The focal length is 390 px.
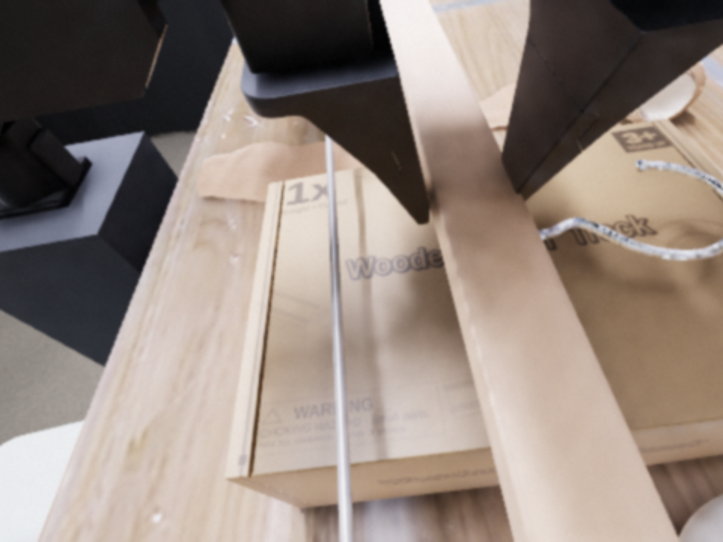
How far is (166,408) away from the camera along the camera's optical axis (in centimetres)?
21.7

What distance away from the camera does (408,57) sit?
0.584 feet

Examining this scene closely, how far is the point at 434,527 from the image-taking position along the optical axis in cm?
15.9

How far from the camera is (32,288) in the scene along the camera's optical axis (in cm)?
36.8

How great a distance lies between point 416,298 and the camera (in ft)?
0.477

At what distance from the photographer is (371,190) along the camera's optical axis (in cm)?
18.8

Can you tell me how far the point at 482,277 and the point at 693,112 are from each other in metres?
0.310

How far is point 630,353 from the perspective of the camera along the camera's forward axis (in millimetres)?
117

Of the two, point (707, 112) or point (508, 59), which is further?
point (508, 59)

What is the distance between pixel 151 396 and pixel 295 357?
0.128 meters

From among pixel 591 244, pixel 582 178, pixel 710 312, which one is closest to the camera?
pixel 710 312

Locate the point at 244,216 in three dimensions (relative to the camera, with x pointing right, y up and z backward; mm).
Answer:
(-85, 41, -300)

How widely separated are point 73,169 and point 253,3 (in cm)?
37.0

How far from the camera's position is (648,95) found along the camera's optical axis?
3.11 inches

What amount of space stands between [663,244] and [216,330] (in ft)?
0.758

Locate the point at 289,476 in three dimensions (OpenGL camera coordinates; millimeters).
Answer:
(-21, -64, -123)

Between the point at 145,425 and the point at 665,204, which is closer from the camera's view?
the point at 665,204
